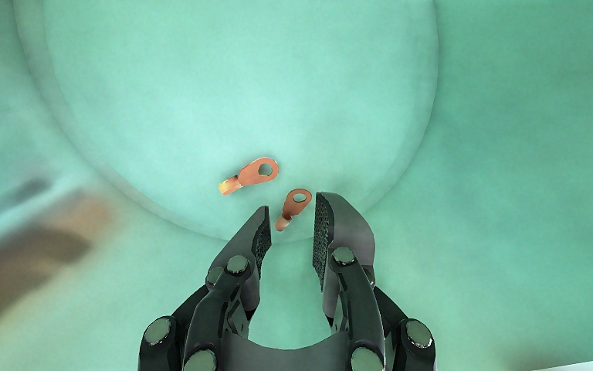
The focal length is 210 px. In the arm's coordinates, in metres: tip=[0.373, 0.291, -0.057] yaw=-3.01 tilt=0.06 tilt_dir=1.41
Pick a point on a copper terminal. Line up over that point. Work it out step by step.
Copper terminal: at (290, 209)
Going straight down, the gripper lands at: (293, 199)
Error right in the picture ≈ -0.001 m
Error up in the picture ≈ -0.009 m
Picture right, in the arm's axes = (cos(yaw), sin(yaw)) = (cos(-3.01), sin(-3.01)) = (-0.991, -0.131)
Picture up, in the arm's axes = (-sin(yaw), cos(yaw)) = (0.131, -0.991)
Move = error right × picture right + error up × picture up = -0.001 × (-0.991, -0.131) + (-0.009) × (0.131, -0.991) = (0.000, 0.009) m
Goal = tip + move = (0.373, 0.291) + (0.000, 0.009) = (0.373, 0.300) m
Distance to move = √(0.000² + 0.009²) = 0.009 m
Lined up before moving (within 0.02 m)? 0.009 < 0.02, so yes
